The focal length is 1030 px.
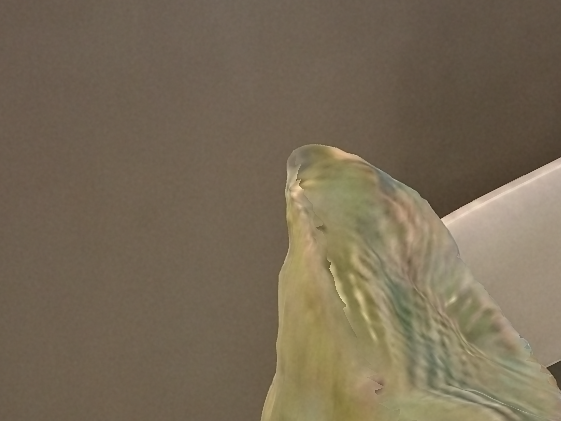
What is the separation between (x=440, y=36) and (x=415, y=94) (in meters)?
0.016

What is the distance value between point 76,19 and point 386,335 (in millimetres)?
166

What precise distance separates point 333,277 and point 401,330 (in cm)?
1.1

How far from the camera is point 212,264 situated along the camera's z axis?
270 millimetres

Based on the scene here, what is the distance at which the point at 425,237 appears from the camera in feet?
0.486

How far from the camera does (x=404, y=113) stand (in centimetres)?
26.8

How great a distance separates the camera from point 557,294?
0.213 metres

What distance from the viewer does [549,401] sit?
0.129 meters

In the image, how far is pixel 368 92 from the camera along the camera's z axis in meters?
0.268

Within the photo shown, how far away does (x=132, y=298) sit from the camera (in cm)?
27.1

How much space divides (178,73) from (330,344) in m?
0.150

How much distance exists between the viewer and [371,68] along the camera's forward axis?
0.878ft

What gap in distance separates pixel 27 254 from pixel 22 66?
48mm

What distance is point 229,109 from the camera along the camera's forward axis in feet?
0.883

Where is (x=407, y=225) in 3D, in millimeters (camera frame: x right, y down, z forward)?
(18, 2, 148)

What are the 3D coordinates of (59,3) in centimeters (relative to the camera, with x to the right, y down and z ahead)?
(-5.6, -5.3, 27.0)

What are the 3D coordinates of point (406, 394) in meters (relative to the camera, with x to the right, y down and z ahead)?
(0.015, 0.023, 0.125)
